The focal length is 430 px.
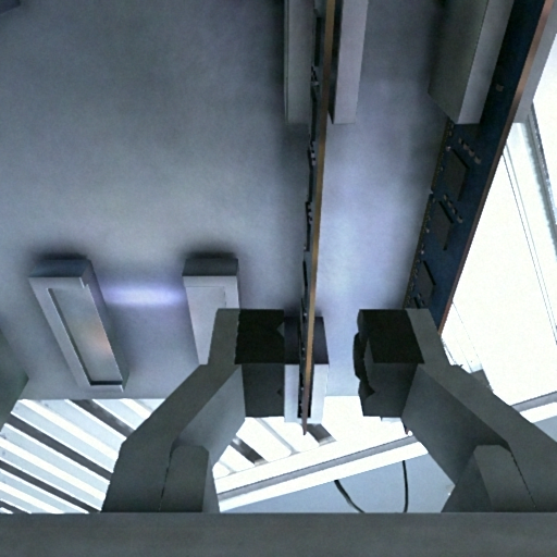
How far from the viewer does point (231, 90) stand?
0.11m

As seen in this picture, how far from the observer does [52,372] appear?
0.575 ft

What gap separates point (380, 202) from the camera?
12.8 cm

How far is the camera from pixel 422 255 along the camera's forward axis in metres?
0.13

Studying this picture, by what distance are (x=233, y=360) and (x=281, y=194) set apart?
0.199 ft

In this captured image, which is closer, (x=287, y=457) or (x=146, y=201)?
(x=146, y=201)

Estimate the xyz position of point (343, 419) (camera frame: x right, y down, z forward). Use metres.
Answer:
(0.032, 0.069, 0.212)

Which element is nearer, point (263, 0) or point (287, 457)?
point (263, 0)

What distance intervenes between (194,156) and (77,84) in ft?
0.11

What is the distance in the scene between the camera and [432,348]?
3.27 inches

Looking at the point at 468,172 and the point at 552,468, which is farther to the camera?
the point at 468,172

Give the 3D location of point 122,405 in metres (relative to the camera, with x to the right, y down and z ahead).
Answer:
(-0.073, 0.059, 0.203)

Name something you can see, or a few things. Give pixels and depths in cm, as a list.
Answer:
- ram (316, 118): 9.1 cm

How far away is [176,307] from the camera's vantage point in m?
0.15

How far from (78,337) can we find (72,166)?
0.206 feet

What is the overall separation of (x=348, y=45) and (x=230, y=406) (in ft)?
0.23

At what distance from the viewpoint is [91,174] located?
0.12m

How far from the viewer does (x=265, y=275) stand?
145 millimetres
